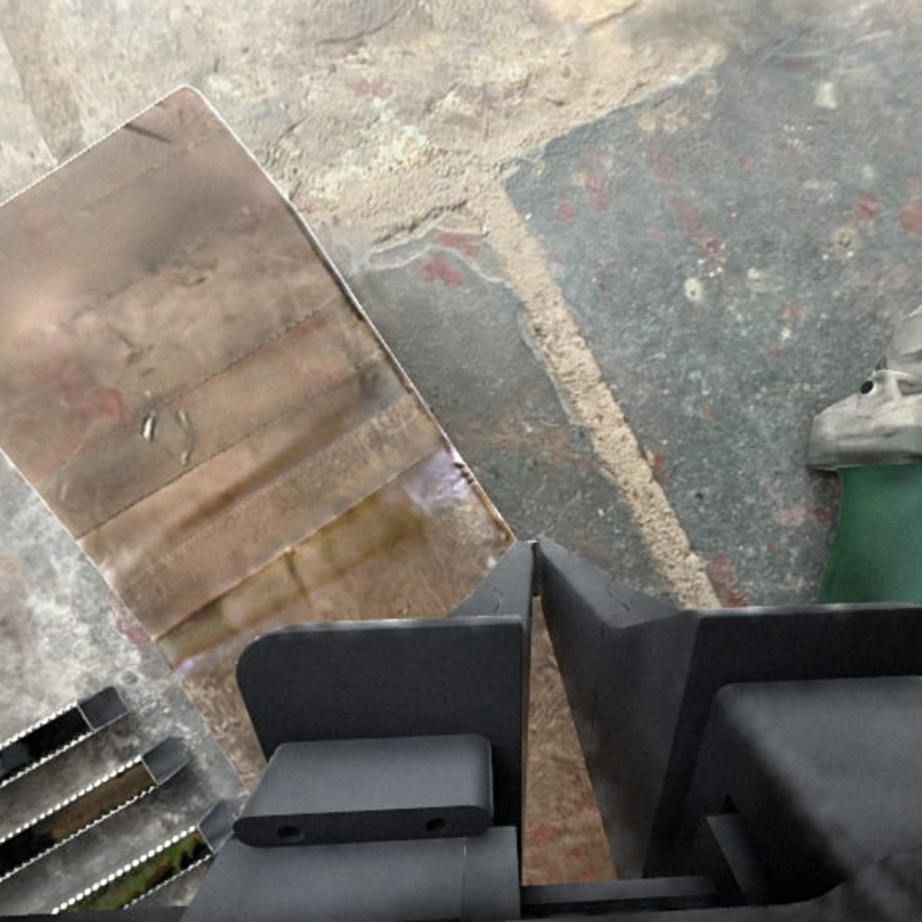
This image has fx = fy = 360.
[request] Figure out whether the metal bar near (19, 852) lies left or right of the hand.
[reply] left
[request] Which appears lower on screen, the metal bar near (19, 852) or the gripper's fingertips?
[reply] the metal bar near (19, 852)
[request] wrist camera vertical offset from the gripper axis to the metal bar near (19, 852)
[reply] 208 mm down
